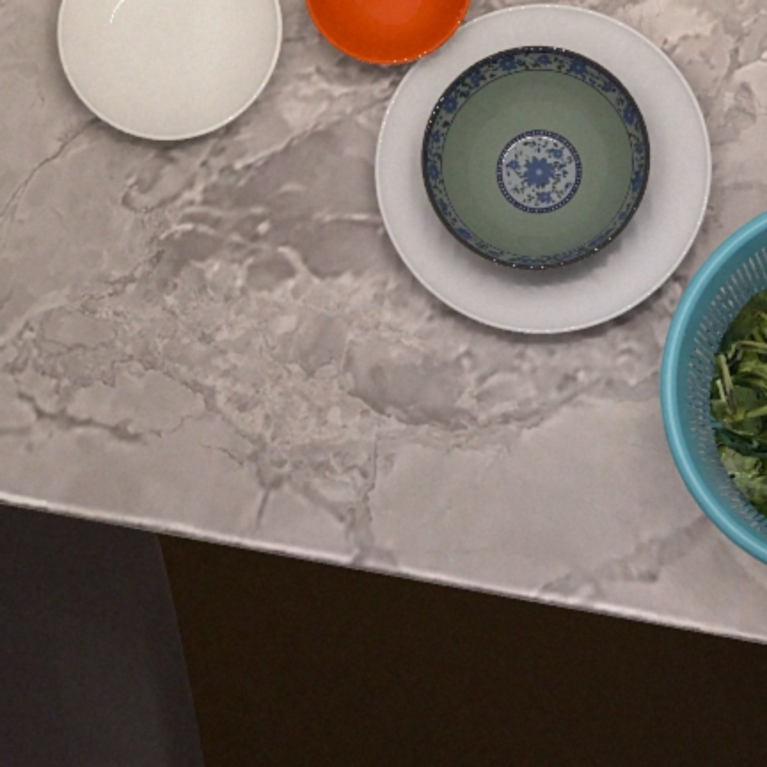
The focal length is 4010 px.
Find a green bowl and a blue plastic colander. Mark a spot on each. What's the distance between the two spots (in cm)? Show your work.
Green bowl: at (510, 196), depth ~ 273.0 cm
Blue plastic colander: at (714, 508), depth ~ 261.3 cm
Offset across the image ~ 25.0 cm
Depth offset = 273.0 - 261.3 = 11.7 cm
Distance = sqrt(offset across the image**2 + depth offset**2) = sqrt(25.0**2 + 11.7**2) = 27.6 cm
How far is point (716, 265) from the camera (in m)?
2.639
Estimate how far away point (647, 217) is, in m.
2.729
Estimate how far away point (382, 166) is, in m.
2.721
